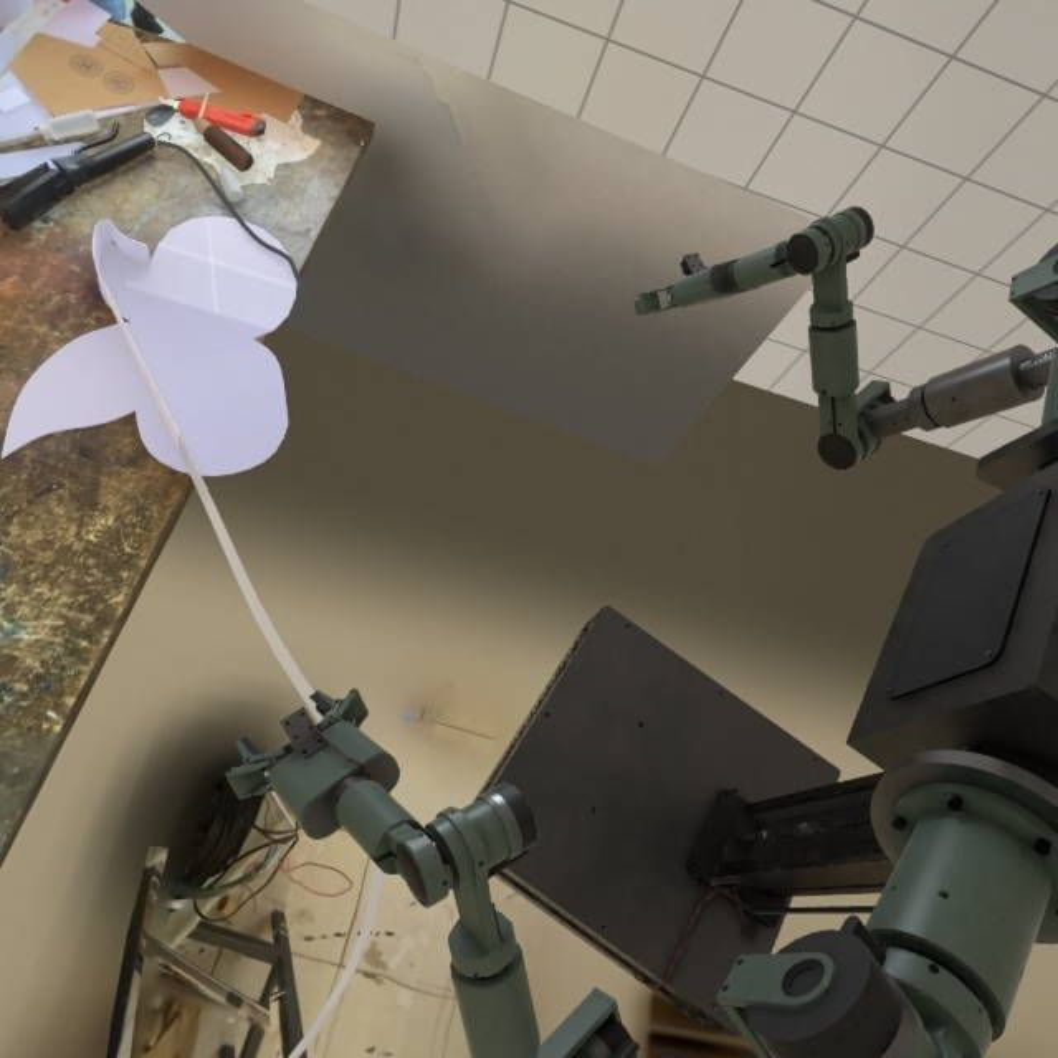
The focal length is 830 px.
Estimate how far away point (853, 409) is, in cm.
116.7
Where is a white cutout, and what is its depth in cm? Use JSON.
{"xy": [215, 311], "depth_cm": 129.2}
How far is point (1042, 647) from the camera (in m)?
0.601
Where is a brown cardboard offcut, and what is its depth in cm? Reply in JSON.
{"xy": [80, 76], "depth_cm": 140.5}
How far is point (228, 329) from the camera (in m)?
1.285
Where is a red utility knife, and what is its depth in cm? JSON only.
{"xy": [228, 123], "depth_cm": 143.9}
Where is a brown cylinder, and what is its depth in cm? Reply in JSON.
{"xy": [230, 144], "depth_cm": 139.9}
